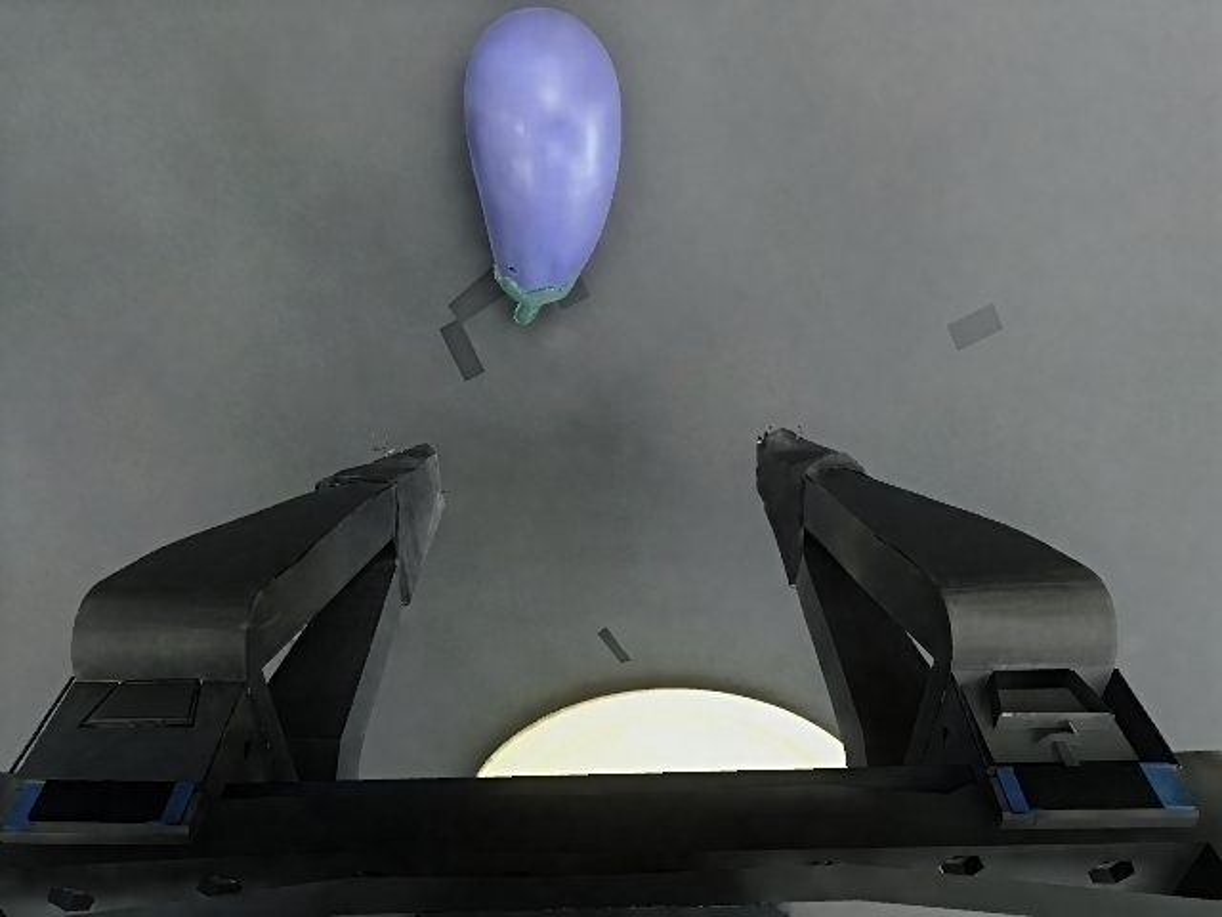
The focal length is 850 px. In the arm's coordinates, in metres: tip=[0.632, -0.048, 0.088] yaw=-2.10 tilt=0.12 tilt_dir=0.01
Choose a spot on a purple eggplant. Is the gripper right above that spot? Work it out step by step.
Purple eggplant: pixel (533, 119)
Spot straight below the gripper: (617, 295)
Offset right in the picture ~ -0.017 m
Offset up in the picture ~ 0.054 m
Picture right, in the arm's axes = (cos(yaw), sin(yaw)) = (cos(-2.10), sin(-2.10)) = (-0.505, -0.863)
Picture up, in the arm's axes = (-sin(yaw), cos(yaw)) = (0.863, -0.505)
Move = offset right * picture right + offset up * picture up = -0.017 * (-0.505, -0.863) + 0.054 * (0.863, -0.505) = (0.055, -0.013) m
Goal = tip + move = (0.632, -0.048) + (0.055, -0.013) = (0.687, -0.061) m
Length of the move = sqrt(0.055**2 + (-0.013)**2) = 0.057 m
Lined up (within 0.02 m)? 0.057 >= 0.02, so no
